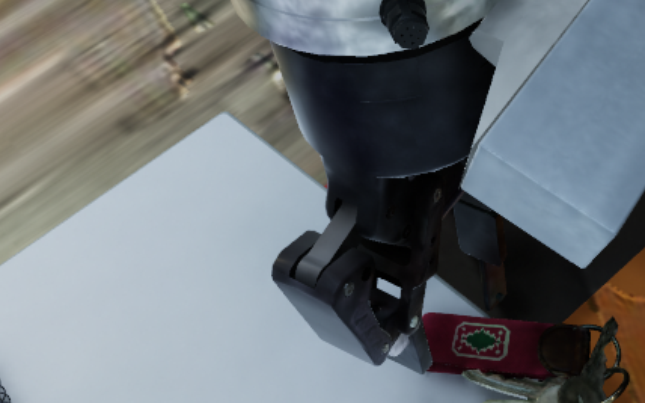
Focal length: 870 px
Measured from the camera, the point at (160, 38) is 1943 mm away.
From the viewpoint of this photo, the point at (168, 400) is 435 mm away.
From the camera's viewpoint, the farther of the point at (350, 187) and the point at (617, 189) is the point at (350, 187).
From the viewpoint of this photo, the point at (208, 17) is 1953 mm away.
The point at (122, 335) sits 470 mm from the camera.
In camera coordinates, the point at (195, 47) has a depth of 1892 mm.
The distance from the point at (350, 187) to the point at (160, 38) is 1731 mm.
